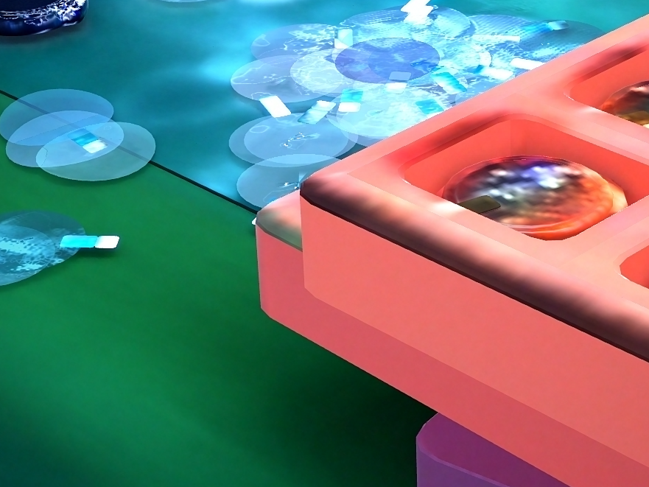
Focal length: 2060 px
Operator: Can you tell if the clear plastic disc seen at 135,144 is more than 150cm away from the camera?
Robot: no
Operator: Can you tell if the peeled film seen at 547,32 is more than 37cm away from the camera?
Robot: yes
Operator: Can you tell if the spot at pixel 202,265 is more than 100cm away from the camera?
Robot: no
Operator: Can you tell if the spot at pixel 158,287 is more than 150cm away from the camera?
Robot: no
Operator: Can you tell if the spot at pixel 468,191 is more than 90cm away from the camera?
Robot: no
